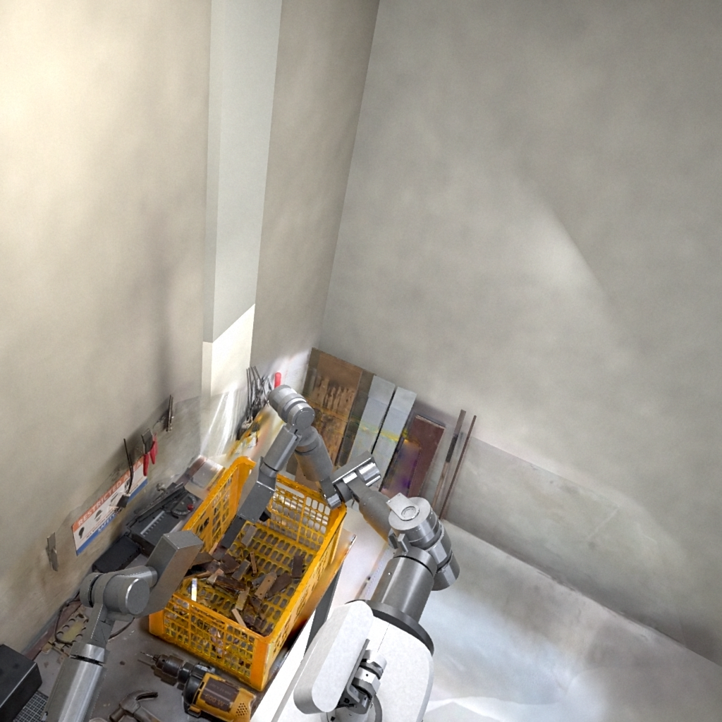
Which sits closer to the camera, the wooden handled hammer at <135, 708> or point <135, 558>, in this frame?
(a) point <135, 558>
(b) the wooden handled hammer at <135, 708>
=> (b)
How far into the scene is the yellow plastic basket at <333, 531>, counting from the camera?
(a) 498 cm
(b) 295 cm
(c) 841 cm
(d) 174 cm
=> (d)
What's the depth of point <27, 708> in this frame?
(a) 158 cm
(b) 104 cm
(c) 69 cm
=> (a)
For my depth test, please say which of point <231, 7> and the yellow power drill at <223, 706> is the farther object.
(a) the yellow power drill at <223, 706>
(b) point <231, 7>
=> (a)
For point <3, 659> and point <417, 460>, which is farther from the camera?
(a) point <3, 659>
(b) point <417, 460>
=> (b)
More than 200 cm between the camera and point <56, 702>?
(a) No
(b) Yes
=> (a)
dist point <417, 460> to the wooden handled hammer at <135, 708>?
(a) 33 cm
(b) 291 cm
(c) 141 cm
(d) 68 cm
=> (c)
distance from camera to point <316, 463>?
(a) 273 cm
(b) 454 cm
(c) 755 cm
(d) 164 cm
=> (d)
